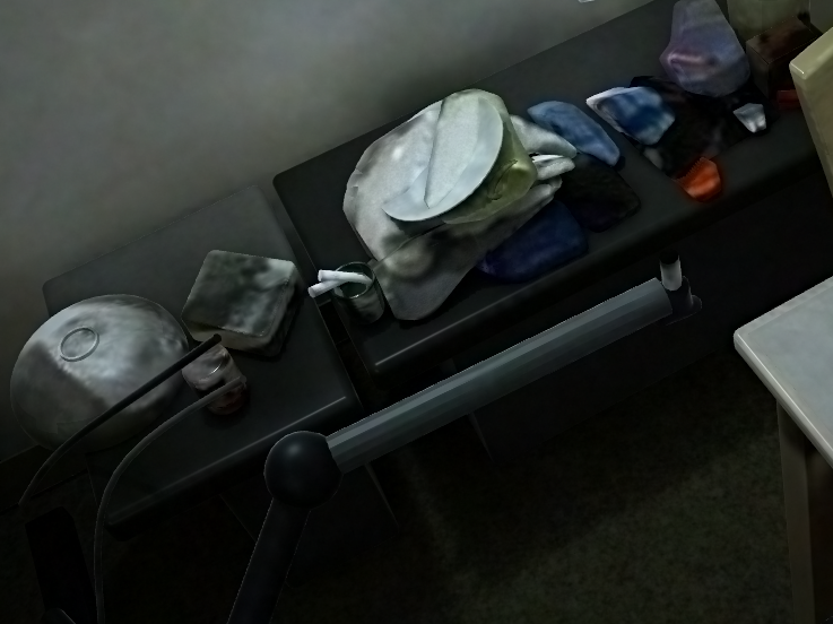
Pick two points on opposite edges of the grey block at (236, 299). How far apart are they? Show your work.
Real span: about 13.8 cm
Edges: (191, 289), (294, 312)
Span in pixels = sqrt((294 - 191)^2 + (312 - 289)^2) = 106 px
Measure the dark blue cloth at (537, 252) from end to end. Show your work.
Real span: about 12.1 cm
Edges: (504, 281), (575, 220)
Span in pixels = sqrt((575 - 504)^2 + (281 - 220)^2) = 94 px
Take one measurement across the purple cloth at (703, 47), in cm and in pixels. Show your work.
Real span: about 11.3 cm
Edges: (663, 68), (734, 32)
Span in pixels = sqrt((734 - 663)^2 + (68 - 32)^2) = 80 px
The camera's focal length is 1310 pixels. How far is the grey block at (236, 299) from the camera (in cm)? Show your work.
Distance from the camera = focal length * real span / span in pixels = 1310 * 13.8 / 106 = 170.5 cm
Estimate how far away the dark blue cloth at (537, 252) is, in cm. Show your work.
Distance from the camera = focal length * real span / span in pixels = 1310 * 12.1 / 94 = 168.6 cm
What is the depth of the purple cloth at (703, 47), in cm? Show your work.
Distance from the camera = focal length * real span / span in pixels = 1310 * 11.3 / 80 = 185.0 cm
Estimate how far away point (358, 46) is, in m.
1.868
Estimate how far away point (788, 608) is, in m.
1.806
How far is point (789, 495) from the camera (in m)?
1.397
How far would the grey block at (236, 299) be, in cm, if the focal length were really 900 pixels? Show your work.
Distance from the camera = focal length * real span / span in pixels = 900 * 13.8 / 106 = 117.2 cm
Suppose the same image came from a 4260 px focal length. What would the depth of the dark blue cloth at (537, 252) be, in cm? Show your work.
Distance from the camera = focal length * real span / span in pixels = 4260 * 12.1 / 94 = 548.4 cm
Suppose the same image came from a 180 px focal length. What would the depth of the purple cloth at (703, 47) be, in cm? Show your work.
Distance from the camera = focal length * real span / span in pixels = 180 * 11.3 / 80 = 25.4 cm
